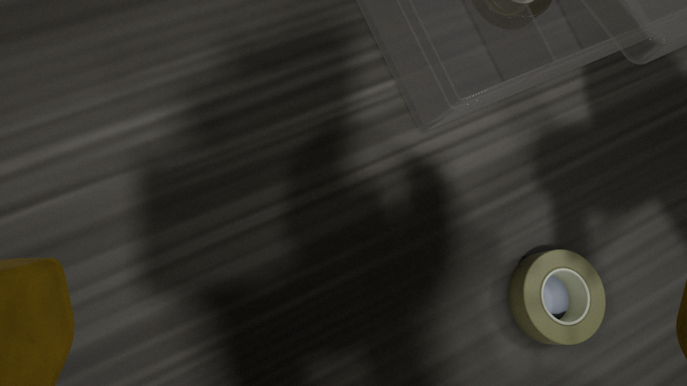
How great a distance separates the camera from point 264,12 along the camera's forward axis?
1.172 feet

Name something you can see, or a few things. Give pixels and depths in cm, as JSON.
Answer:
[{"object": "pale yellow tape roll", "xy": [562, 312], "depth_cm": 36.7}]

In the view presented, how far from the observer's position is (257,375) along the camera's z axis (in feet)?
1.023

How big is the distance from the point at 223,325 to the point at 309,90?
14.2 centimetres

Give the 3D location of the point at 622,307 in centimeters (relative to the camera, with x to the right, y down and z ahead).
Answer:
(17.5, 7.2, 38.0)

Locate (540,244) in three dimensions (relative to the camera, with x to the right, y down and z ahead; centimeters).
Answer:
(12.2, 3.2, 37.4)

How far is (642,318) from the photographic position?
382mm

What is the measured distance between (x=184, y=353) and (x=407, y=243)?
0.446ft

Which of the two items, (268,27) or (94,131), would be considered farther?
(268,27)

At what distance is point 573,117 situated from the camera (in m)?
0.401

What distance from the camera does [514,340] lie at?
355 millimetres

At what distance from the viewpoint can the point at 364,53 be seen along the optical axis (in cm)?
36.9

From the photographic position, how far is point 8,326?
7.7 cm

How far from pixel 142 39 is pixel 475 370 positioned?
0.263 m

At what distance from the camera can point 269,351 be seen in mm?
316

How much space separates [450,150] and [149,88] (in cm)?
17.9

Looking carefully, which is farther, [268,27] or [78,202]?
[268,27]

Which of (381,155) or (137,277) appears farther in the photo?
(381,155)
